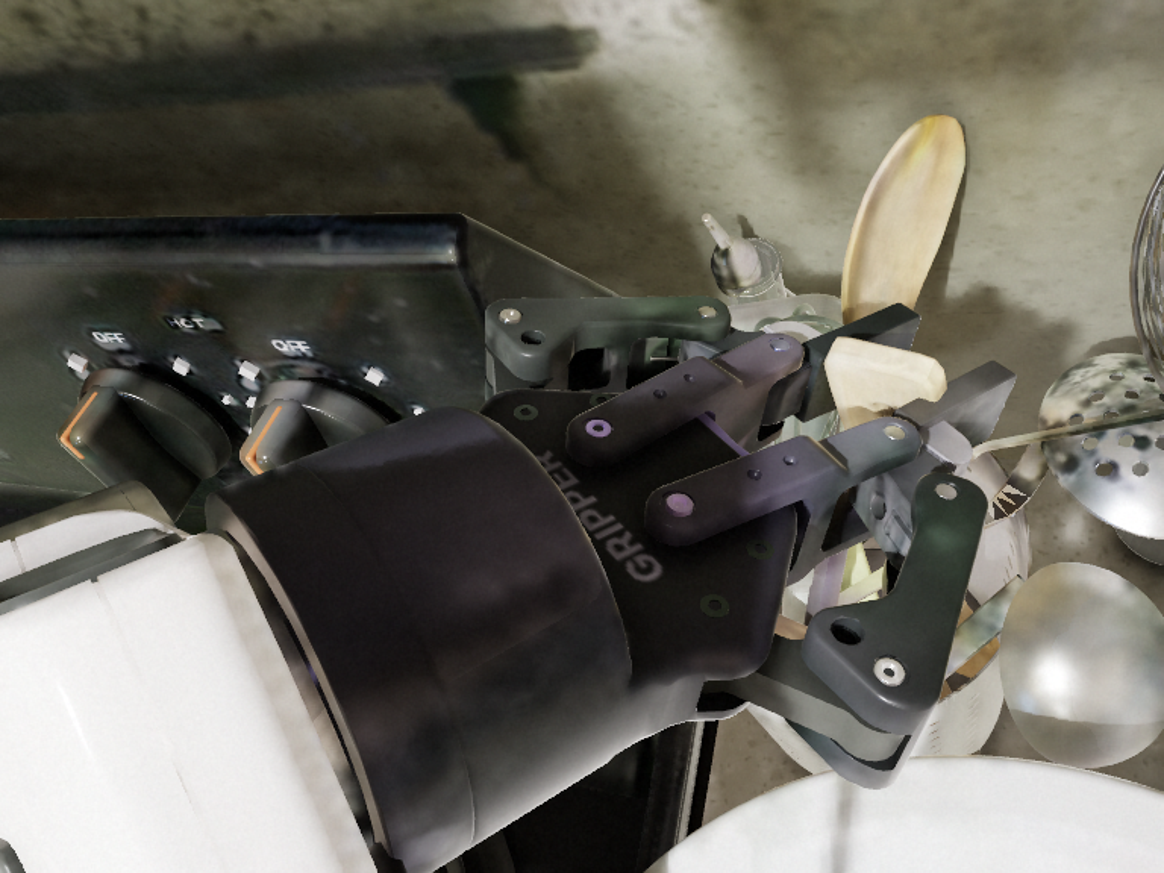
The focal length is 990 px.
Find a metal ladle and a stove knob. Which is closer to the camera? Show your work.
Metal ladle: at (1108, 631), depth ~ 26.1 cm
Stove knob: at (111, 429), depth ~ 31.4 cm
Depths: 26.1 < 31.4
Closer to the camera: metal ladle
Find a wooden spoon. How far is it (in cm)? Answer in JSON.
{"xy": [898, 209], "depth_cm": 31.1}
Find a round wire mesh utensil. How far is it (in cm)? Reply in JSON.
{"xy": [1157, 376], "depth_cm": 26.9}
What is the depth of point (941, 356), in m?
0.433
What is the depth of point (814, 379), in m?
0.237
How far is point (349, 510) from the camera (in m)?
0.151
